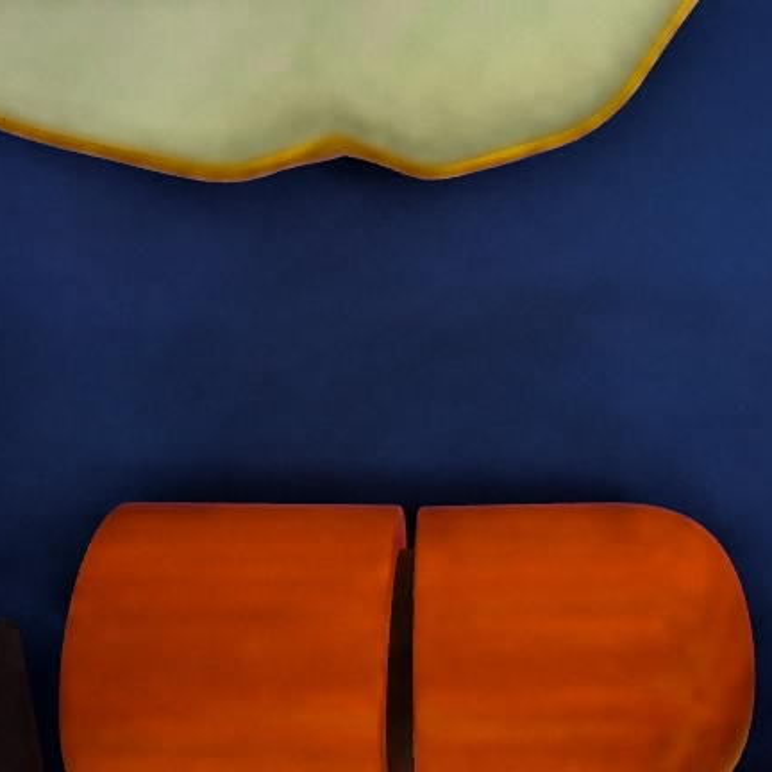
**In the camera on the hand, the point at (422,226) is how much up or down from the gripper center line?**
Approximately 4.2cm up.

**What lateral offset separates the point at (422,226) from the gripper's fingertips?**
Probably 0.3cm left.

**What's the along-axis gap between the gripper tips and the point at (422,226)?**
1.8cm along the approach axis.

